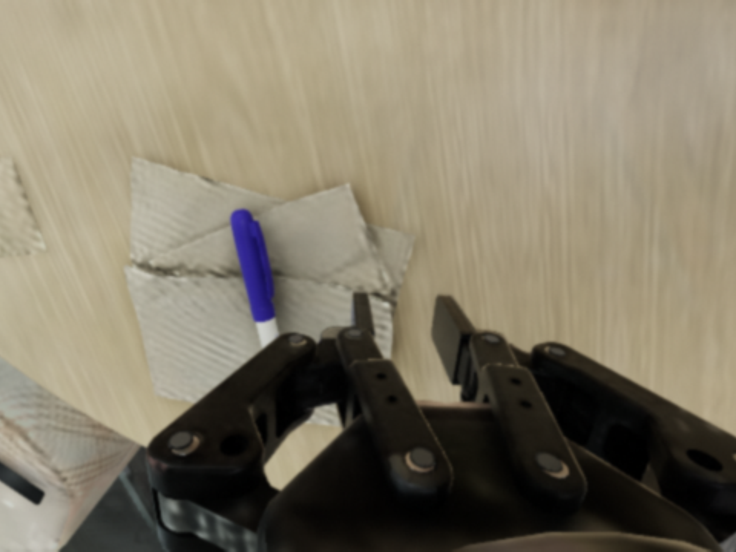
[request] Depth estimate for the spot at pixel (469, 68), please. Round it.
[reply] 18 centimetres.
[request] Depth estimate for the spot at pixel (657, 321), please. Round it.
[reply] 21 centimetres.
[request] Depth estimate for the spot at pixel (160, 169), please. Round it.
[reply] 20 centimetres.
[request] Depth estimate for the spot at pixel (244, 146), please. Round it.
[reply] 20 centimetres.
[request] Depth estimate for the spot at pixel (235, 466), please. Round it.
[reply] 7 centimetres.
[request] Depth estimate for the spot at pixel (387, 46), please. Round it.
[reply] 18 centimetres.
